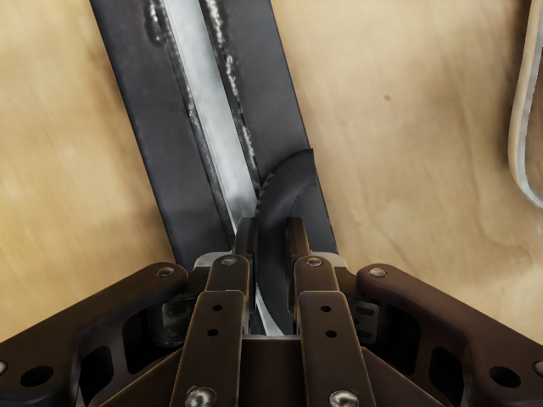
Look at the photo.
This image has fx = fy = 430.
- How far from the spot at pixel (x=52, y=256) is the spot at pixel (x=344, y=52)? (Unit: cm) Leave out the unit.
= 15.9
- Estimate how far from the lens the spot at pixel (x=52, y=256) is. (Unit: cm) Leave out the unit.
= 19.6
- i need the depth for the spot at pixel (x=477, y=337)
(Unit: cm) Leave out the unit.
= 9.8
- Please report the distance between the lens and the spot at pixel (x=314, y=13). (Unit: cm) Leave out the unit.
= 18.3
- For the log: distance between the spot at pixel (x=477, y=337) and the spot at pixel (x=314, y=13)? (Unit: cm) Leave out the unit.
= 14.3
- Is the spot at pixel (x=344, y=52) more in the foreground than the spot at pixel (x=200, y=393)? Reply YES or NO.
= NO
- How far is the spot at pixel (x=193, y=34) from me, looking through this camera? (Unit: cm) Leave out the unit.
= 17.9
